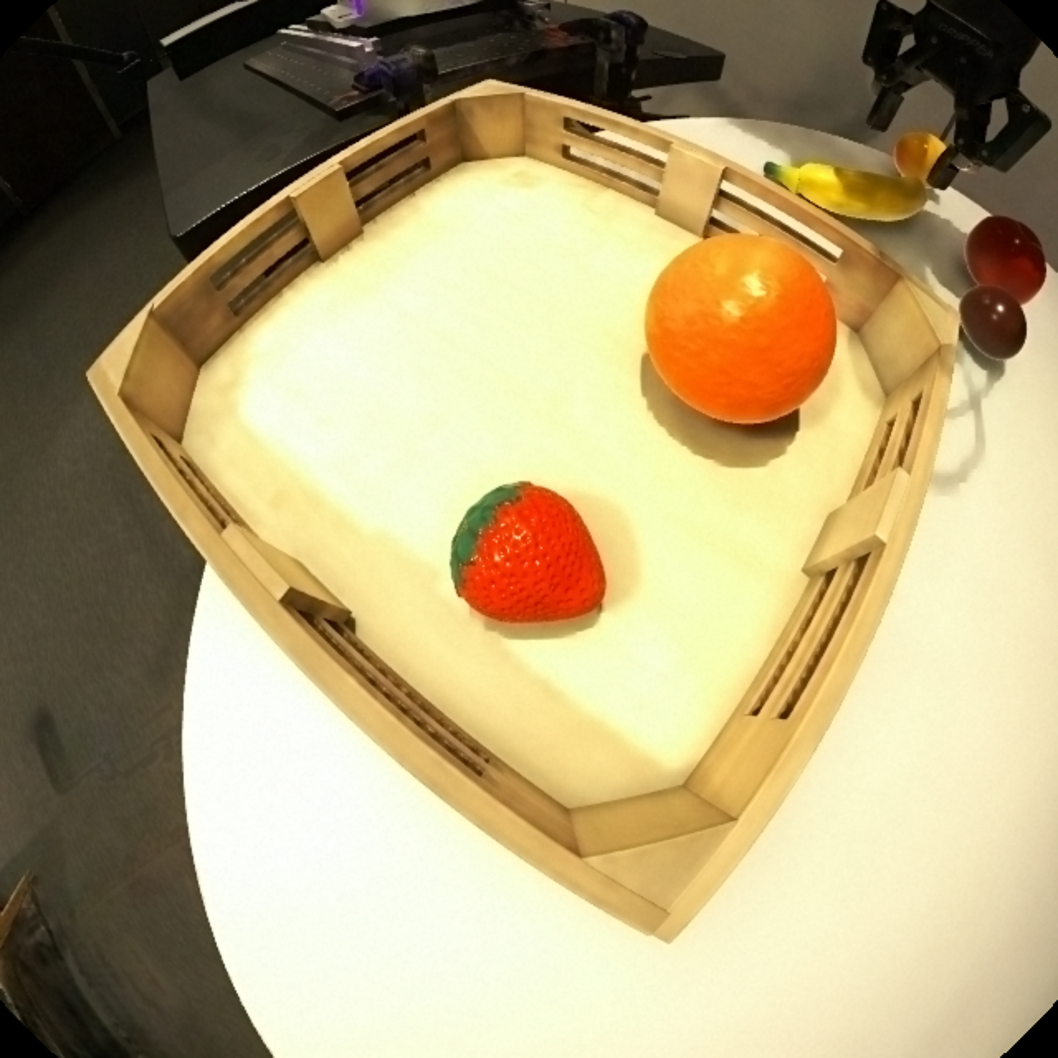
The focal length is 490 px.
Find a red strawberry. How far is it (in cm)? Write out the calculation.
Location: (549, 569)
Edge pixels: (449, 567), (593, 541)
Size in the image = sqrt((593 - 449)^2 + (567 - 541)^2) = 146 px
Actual size ≈ 4.3 cm
Distance from the camera = focal length * actual size / size in the image = 490 * 4.3 / 146 = 14.4 cm
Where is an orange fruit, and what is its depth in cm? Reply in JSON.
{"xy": [734, 301], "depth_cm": 12.7}
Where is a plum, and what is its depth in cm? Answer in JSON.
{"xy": [997, 316], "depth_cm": 18.0}
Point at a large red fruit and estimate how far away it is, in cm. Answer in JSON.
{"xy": [991, 255], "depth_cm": 20.5}
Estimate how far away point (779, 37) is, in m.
0.606
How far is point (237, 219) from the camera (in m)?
0.266
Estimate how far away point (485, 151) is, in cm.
24.1
